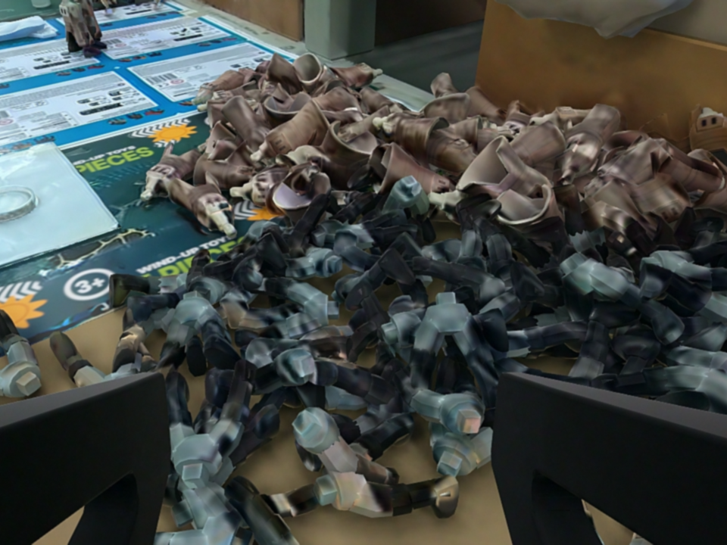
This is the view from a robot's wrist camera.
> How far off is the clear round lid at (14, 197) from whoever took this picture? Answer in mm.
332
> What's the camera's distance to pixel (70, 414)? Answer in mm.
48
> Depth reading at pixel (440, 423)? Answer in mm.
197
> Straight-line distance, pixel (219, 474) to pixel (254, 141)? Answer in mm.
217
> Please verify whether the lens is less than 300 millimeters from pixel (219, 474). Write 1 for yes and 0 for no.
1
